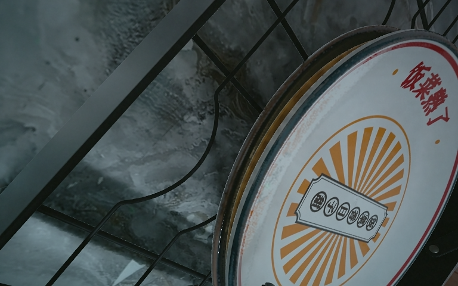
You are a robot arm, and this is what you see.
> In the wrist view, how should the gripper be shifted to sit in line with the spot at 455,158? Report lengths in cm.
Right 14.8 centimeters; up 1.2 centimeters
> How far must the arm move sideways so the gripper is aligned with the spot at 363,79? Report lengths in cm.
Right 5.5 centimeters
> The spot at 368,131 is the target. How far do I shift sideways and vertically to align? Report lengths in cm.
Right 6.9 centimeters; up 4.2 centimeters
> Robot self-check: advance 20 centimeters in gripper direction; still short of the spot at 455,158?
No
